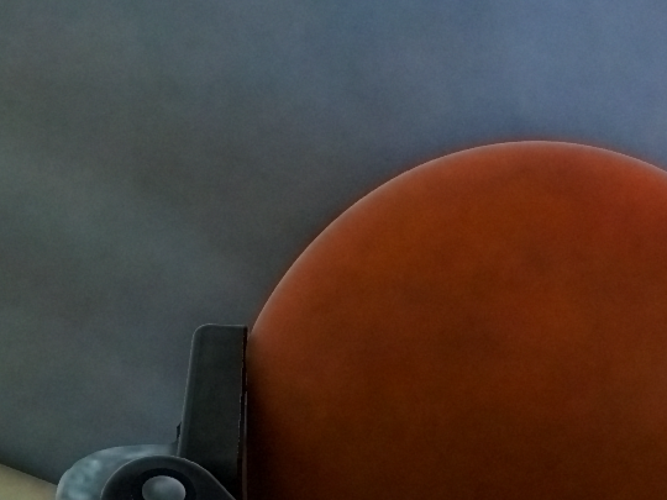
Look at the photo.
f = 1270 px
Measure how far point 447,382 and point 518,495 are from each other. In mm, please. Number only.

13

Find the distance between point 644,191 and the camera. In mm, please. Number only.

137

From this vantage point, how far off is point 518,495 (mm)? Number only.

122

